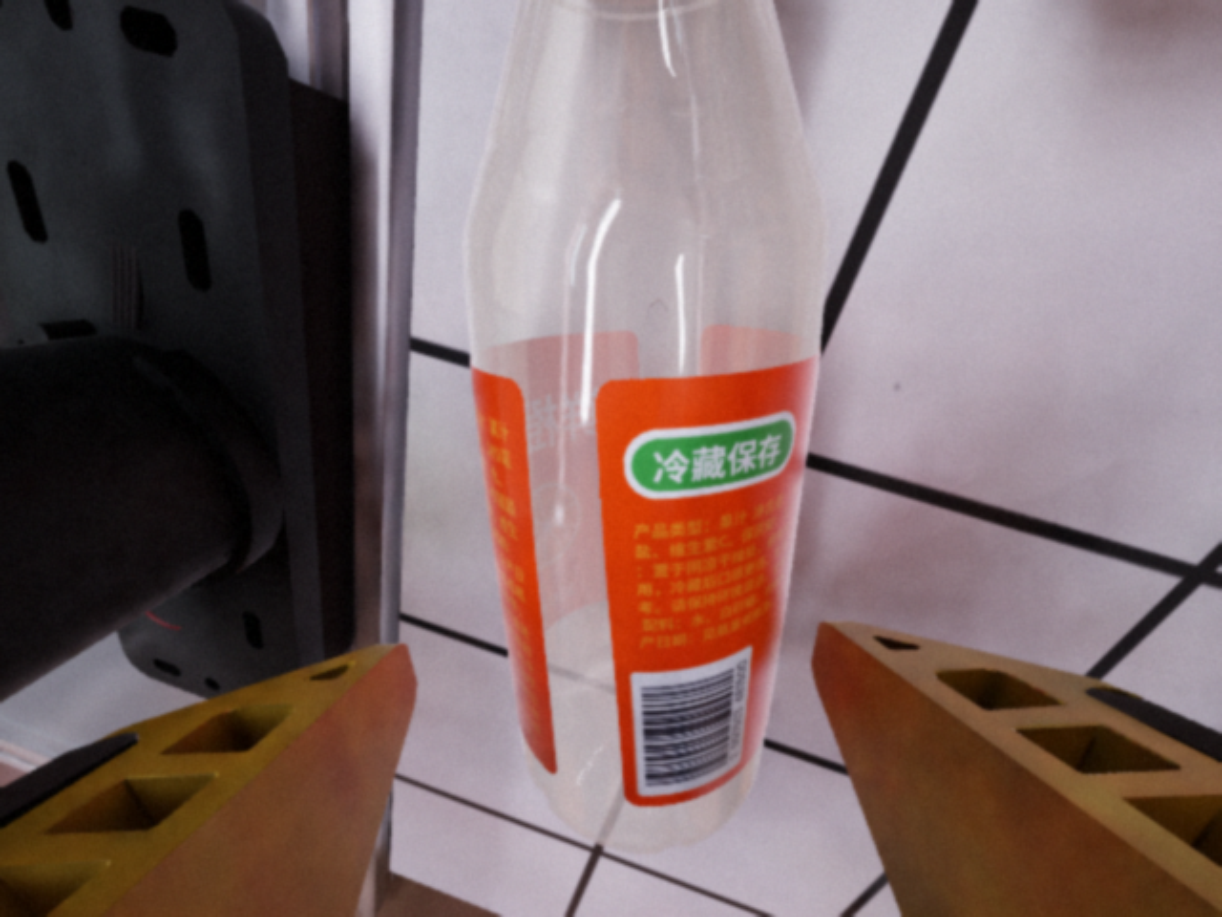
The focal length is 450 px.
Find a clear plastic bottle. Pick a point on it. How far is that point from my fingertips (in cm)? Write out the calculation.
Where the fingertips would meet: at (608, 653), depth ≈ 8.9 cm
Clear plastic bottle: at (653, 562), depth ≈ 6.2 cm
Forward = object depth - fingertip depth = 6.2 - 8.9 = -2.7 cm
Right of the fingertips ≈ 0.6 cm
Down from the fingertips ≈ -2.4 cm
Distance = √(forward² + right² + down²) = √((-2.7)² + 0.6² + (-2.4)²) = 3.7 cm
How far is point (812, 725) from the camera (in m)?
0.145
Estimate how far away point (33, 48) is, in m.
0.083
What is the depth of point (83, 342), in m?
0.098
